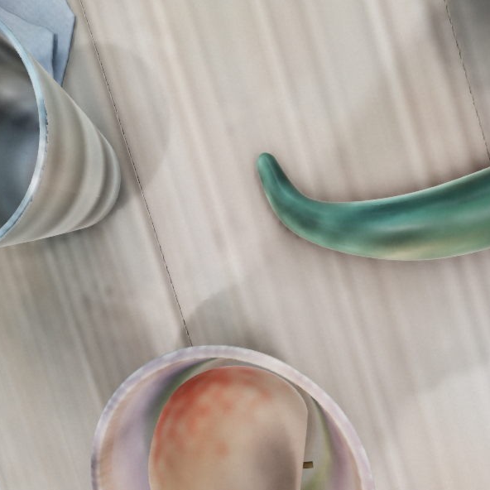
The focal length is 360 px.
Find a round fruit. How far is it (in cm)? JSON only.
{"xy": [210, 477], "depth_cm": 11.2}
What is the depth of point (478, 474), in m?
0.161
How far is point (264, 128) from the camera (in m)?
0.166
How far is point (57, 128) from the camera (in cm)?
11.4
